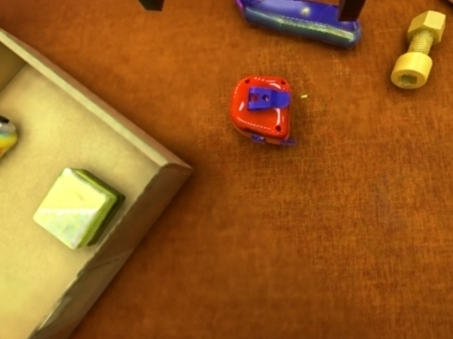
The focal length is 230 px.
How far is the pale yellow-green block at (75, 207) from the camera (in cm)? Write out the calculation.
Physical span ≈ 5.7 cm
Opposite edges: (50, 190), (106, 227)
Span in the image = √((106 − 50)² + (227 − 190)²) = 67 px
Depth = focal length × physical span / span in the image = 230 × 5.7 / 67 = 19.6 cm
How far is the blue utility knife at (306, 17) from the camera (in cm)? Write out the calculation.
Physical span ≈ 13.1 cm
Opposite edges: (235, 1), (361, 31)
Span in the image = √((361 − 235)² + (31 − 1)²) = 130 px
Depth = focal length × physical span / span in the image = 230 × 13.1 / 130 = 23.2 cm
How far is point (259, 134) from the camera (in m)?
0.193
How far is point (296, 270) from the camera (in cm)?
19.5
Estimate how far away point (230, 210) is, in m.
0.209
